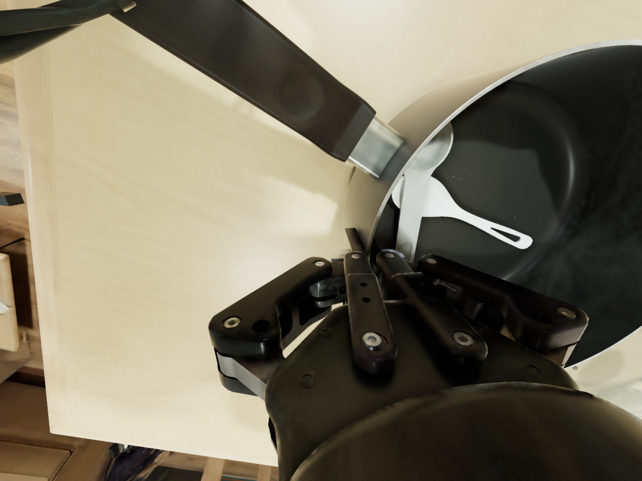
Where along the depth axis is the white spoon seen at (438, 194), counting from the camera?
21.3 centimetres
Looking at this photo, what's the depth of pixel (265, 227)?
23.3 centimetres
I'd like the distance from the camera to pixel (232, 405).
33.8 centimetres
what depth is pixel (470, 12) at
17.3 centimetres
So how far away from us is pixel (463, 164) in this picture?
20.8 centimetres
